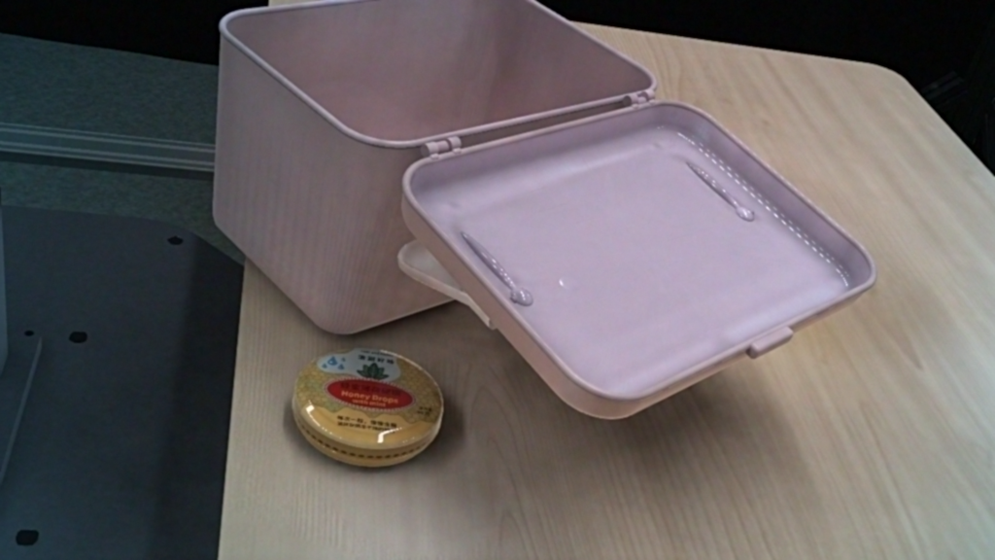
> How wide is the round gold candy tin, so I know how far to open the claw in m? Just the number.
0.071
